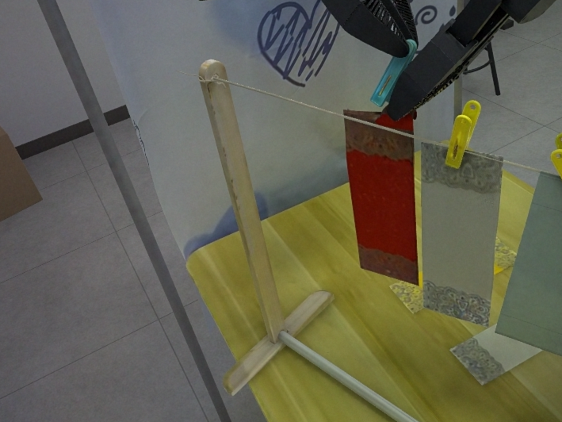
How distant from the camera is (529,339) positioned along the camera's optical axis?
565 mm

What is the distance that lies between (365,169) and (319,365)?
357mm

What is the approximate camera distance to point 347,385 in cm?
77.2

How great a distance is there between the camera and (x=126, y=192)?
1.002 meters

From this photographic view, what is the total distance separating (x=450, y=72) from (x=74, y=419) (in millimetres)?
1660

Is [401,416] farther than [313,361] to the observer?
No

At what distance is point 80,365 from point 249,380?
1.256m

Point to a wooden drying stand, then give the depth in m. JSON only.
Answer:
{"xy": [265, 353], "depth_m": 0.850}

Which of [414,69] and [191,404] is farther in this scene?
[191,404]

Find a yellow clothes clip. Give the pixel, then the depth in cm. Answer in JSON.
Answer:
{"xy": [458, 141], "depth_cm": 46.0}

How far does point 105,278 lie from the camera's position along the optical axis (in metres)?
2.211

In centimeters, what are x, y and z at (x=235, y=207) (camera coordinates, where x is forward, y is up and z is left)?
(69.5, 0.4, 5.5)

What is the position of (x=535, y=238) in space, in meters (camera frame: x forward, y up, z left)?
(0.488, -0.023, -0.216)

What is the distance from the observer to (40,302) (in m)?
2.169

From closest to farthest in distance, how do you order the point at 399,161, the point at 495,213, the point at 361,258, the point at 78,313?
the point at 495,213
the point at 399,161
the point at 361,258
the point at 78,313

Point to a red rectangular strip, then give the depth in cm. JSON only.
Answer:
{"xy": [388, 209], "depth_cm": 57.5}

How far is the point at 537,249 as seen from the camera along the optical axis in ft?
1.622

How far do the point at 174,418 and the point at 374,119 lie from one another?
1399mm

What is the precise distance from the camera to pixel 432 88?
44.3cm

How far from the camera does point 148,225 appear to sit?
1.062m
